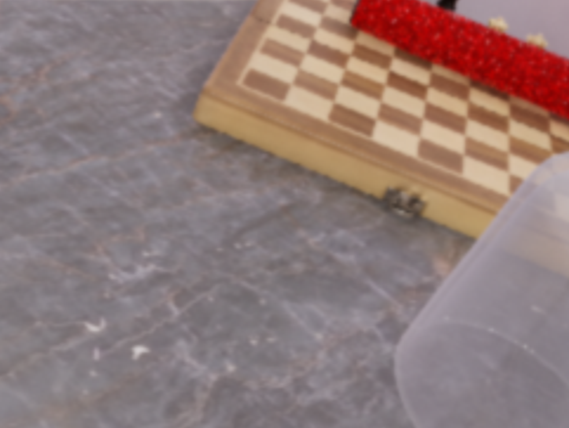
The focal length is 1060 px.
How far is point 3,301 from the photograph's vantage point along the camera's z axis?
1.640 ft

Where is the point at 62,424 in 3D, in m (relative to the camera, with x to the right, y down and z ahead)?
(-0.095, 0.090, 0.455)

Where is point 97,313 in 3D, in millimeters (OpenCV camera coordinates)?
(-91, 49, 520)

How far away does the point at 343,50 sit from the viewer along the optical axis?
82.2 cm

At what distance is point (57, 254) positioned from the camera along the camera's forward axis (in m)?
0.54

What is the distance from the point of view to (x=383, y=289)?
2.065 ft

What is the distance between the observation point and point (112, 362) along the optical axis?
0.50 metres

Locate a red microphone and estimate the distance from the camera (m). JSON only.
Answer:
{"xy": [388, 15], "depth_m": 0.842}

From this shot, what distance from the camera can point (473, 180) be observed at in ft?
2.36

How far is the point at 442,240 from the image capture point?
0.70 metres

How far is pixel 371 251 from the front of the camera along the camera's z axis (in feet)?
2.16
